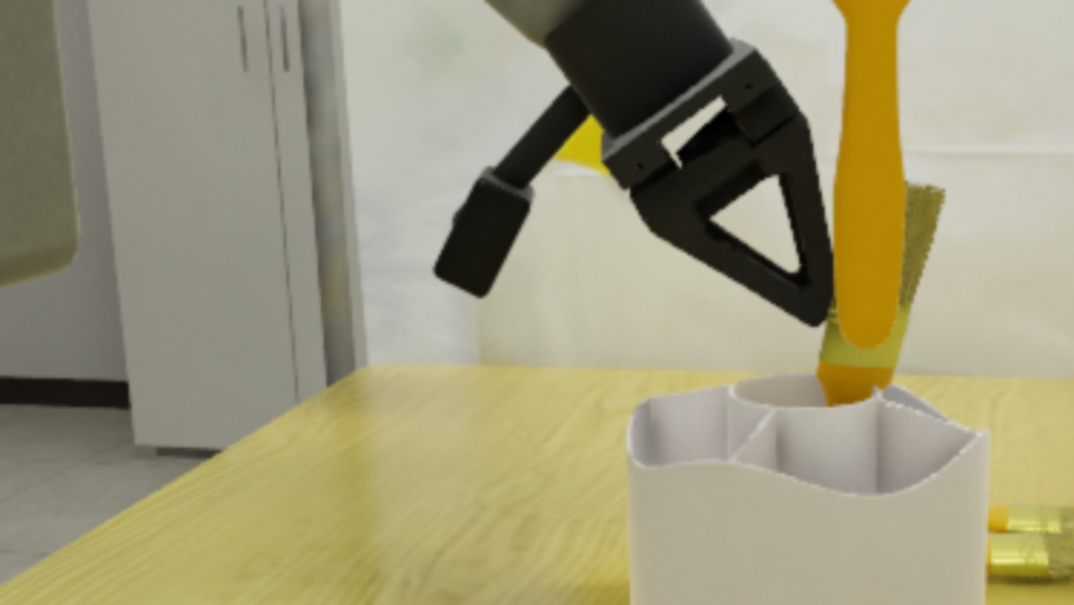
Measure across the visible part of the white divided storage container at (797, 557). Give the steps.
True size ≈ 11.7 cm
Edge pixels: (630, 579), (984, 579)
Size in pixels = 984 - 630 = 354 px
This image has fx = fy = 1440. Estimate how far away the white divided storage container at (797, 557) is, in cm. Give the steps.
Distance = focal length · true size / size in pixels = 1440 · 11.7 / 354 = 47.6 cm
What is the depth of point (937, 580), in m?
0.454
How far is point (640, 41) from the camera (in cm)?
50.3
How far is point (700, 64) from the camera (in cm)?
50.9
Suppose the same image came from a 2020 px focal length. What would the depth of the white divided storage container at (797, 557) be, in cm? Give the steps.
Distance = focal length · true size / size in pixels = 2020 · 11.7 / 354 = 66.8 cm
